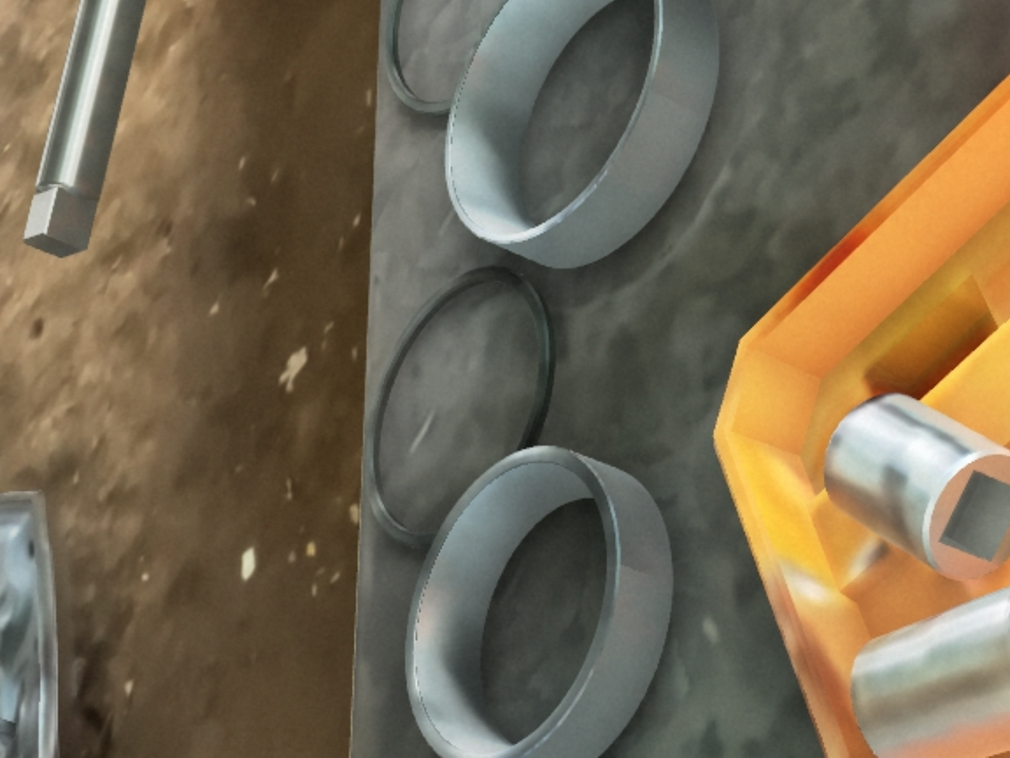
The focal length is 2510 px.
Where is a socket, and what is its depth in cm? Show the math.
Location: (924, 486)
Opposite edges: (892, 544), (964, 426)
Apparent size = √((964 − 892)² + (544 − 426)²) = 138 px
Real size ≈ 2.5 cm
Distance = focal length × real size ÷ apparent size = 2510 × 2.5 ÷ 138 = 45.5 cm
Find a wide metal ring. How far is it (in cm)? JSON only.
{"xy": [553, 16], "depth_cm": 64.0}
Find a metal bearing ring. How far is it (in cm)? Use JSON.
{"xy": [623, 506], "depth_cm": 54.6}
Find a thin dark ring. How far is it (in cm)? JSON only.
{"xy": [393, 527], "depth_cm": 63.1}
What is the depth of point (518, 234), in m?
0.599
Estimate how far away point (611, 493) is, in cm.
54.7
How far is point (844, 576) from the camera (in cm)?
48.2
